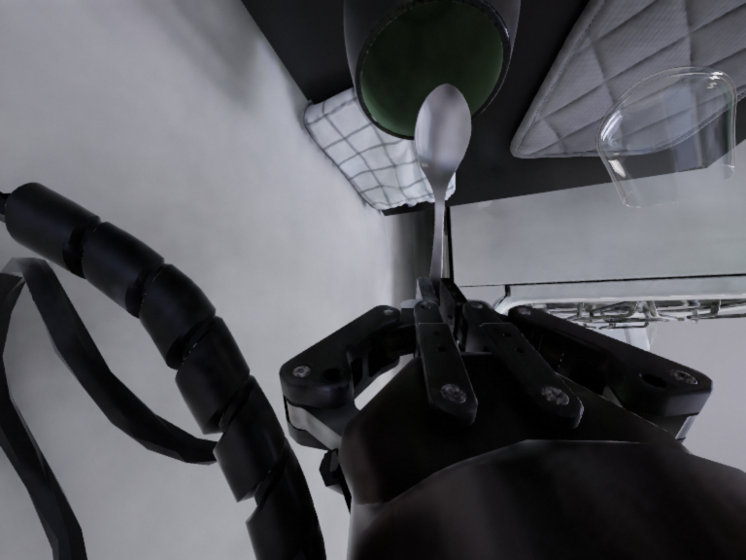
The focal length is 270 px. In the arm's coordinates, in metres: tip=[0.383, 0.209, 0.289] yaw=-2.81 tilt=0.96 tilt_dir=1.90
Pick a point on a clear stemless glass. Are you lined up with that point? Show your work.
Clear stemless glass: pixel (685, 156)
Going straight down, the gripper lands at: (423, 38)
Offset right in the picture ≈ 0.211 m
Offset up in the picture ≈ -0.028 m
Picture right, in the arm's axes = (cos(yaw), sin(yaw)) = (cos(-2.81), sin(-2.81)) = (-0.946, -0.326)
Picture up, in the arm's axes = (-sin(yaw), cos(yaw)) = (0.326, -0.946)
Move = offset right × picture right + offset up × picture up = 0.211 × (-0.946, -0.326) + (-0.028) × (0.326, -0.946) = (-0.209, -0.042) m
Goal = tip + move = (0.383, 0.209) + (-0.209, -0.042) = (0.174, 0.167) m
Distance to move = √((-0.209)² + (-0.042)²) = 0.213 m
Lined up (within 0.02 m)? 0.213 ≥ 0.02, so no
